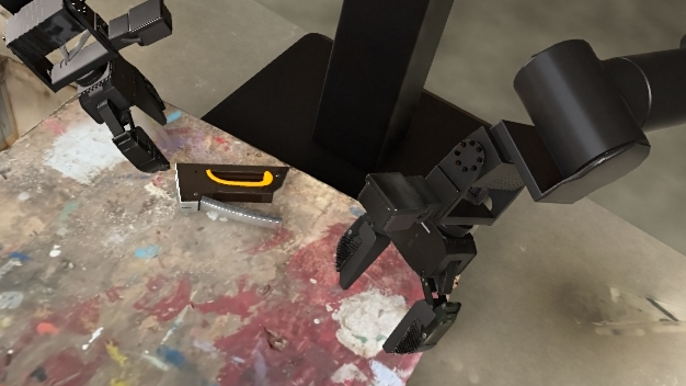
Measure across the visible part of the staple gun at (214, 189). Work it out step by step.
Actual size ≈ 15.1 cm
Opposite edges: (175, 184), (278, 197)
Size in the image = √((278 − 175)² + (197 − 184)²) = 104 px
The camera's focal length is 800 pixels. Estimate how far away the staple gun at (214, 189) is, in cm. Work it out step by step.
Distance from the camera = focal length × actual size / size in the image = 800 × 15.1 / 104 = 116.2 cm
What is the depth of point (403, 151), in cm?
164.4
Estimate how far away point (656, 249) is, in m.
1.91
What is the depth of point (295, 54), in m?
1.80
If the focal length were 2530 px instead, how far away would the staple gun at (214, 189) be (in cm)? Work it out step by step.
Distance from the camera = focal length × actual size / size in the image = 2530 × 15.1 / 104 = 367.3 cm
